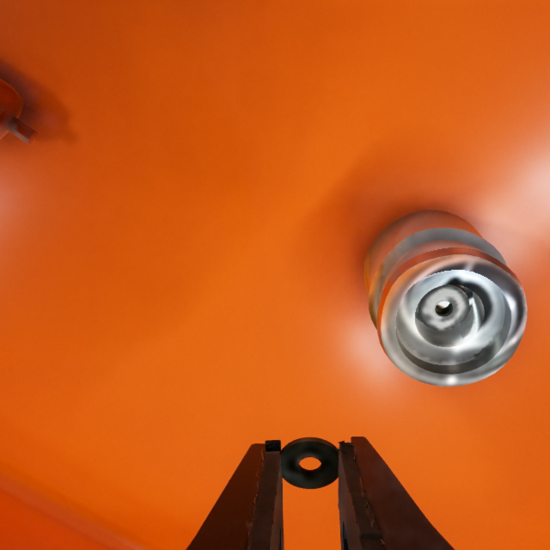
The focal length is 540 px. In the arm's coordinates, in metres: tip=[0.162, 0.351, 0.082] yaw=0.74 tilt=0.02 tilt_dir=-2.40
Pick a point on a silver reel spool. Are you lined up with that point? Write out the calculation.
Silver reel spool: at (446, 242)
Where the gripper would land: (309, 310)
Offset right in the picture ~ 0.030 m
Offset up in the picture ~ 0.027 m
Picture right, in the arm's axes = (cos(yaw), sin(yaw)) = (cos(0.74), sin(0.74)) = (0.738, 0.674)
Picture up, in the arm's axes = (-sin(yaw), cos(yaw)) = (-0.674, 0.738)
Move = offset right * picture right + offset up * picture up = 0.030 * (0.738, 0.674) + 0.027 * (-0.674, 0.738) = (0.004, 0.040) m
New position = tip + move = (0.162, 0.351) + (0.004, 0.040) = (0.166, 0.391) m
Distance to move = sqrt(0.004**2 + 0.040**2) = 0.040 m
Lined up (within 0.02 m)? 0.040 >= 0.02, so no
